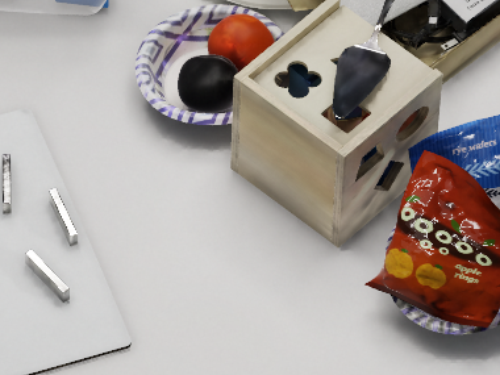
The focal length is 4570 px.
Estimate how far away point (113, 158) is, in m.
4.409
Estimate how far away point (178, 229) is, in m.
4.362
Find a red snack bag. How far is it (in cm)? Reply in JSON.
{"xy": [453, 233], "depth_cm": 426.9}
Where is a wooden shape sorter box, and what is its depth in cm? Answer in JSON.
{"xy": [319, 171], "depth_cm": 429.5}
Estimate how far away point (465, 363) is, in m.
4.285
